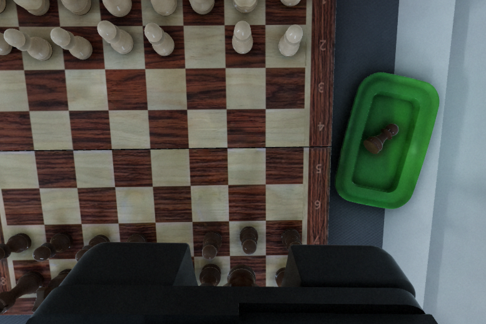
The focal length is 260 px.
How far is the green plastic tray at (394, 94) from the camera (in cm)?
22.1
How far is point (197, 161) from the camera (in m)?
0.208
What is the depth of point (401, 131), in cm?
23.2
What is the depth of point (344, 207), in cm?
24.4
